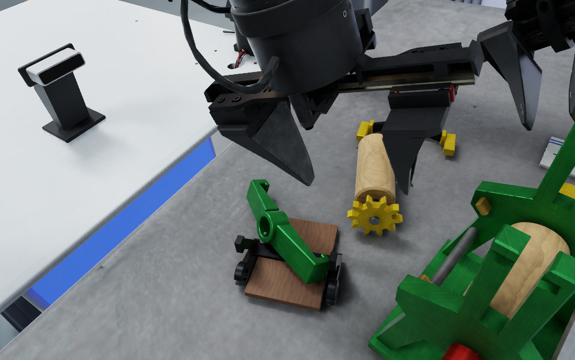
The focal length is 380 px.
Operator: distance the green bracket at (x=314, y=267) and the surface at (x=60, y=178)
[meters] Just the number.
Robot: 0.352
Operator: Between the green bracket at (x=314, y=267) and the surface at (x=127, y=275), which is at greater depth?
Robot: surface at (x=127, y=275)
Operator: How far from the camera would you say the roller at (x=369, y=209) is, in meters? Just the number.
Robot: 0.352
